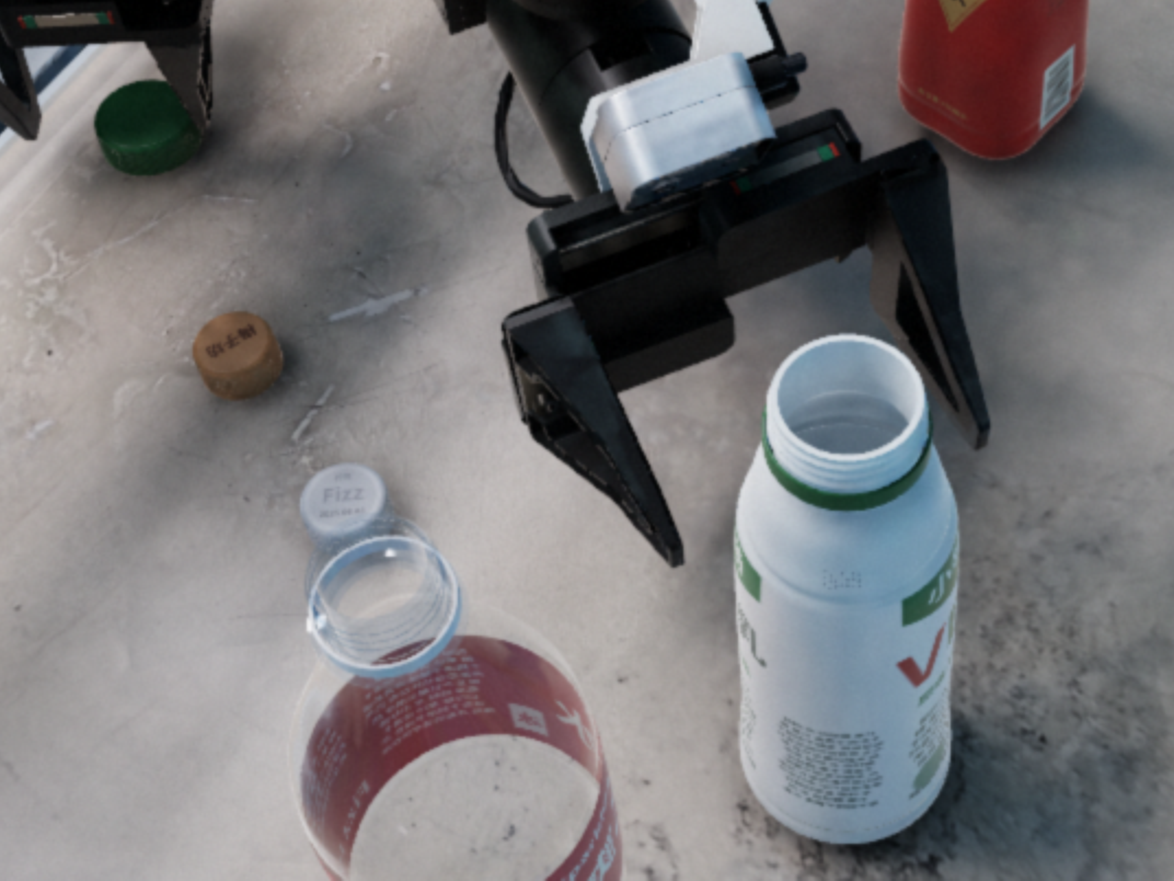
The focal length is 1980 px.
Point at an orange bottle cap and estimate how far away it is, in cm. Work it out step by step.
Position in the image: (237, 338)
Edge pixels: (219, 315), (255, 396)
Size in pixels = √((255 - 219)² + (396 - 315)²) = 89 px
Physical size ≈ 3.2 cm
Distance = focal length × physical size / size in pixels = 1980 × 3.2 / 89 = 71.2 cm
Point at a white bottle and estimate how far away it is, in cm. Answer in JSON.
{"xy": [846, 509], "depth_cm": 45.6}
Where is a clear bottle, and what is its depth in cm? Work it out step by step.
Position in the image: (487, 792)
Edge pixels: (300, 696), (584, 696)
Size in pixels = 584 - 300 = 284 px
Physical size ≈ 6.2 cm
Distance = focal length × physical size / size in pixels = 1980 × 6.2 / 284 = 43.2 cm
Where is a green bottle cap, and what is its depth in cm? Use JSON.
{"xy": [147, 115], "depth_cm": 77.6}
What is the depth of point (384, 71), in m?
0.801
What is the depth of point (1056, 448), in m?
0.675
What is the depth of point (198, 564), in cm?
67.7
